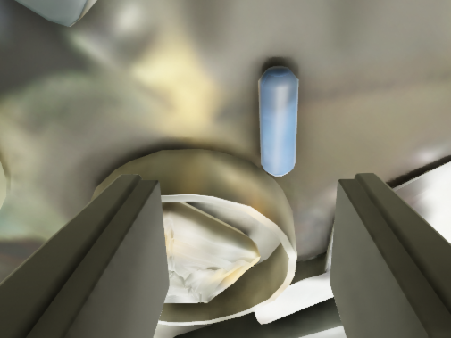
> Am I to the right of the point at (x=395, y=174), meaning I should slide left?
no
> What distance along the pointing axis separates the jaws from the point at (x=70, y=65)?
2.5 inches
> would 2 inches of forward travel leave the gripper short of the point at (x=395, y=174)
yes
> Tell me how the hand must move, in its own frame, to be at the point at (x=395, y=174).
right by 2.2 inches, down by 0.6 inches and forward by 3.1 inches
